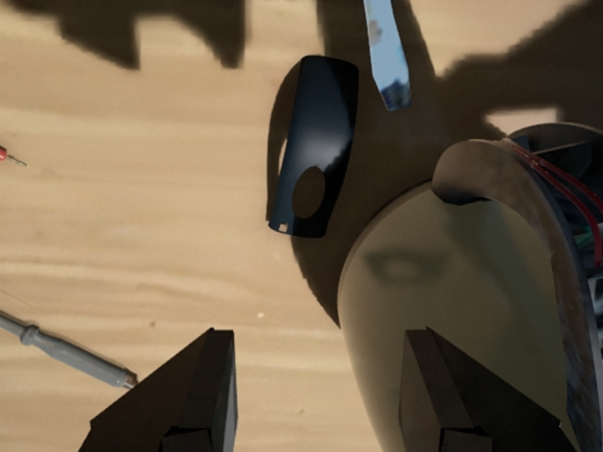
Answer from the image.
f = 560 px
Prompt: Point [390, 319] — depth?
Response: 9.3 inches

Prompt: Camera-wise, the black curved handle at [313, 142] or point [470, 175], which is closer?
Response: point [470, 175]

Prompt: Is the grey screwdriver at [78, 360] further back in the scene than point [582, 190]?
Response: yes

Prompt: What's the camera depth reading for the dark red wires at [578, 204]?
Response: 5.5 inches

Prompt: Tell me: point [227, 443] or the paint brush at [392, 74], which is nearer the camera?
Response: point [227, 443]

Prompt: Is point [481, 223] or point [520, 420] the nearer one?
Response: point [520, 420]

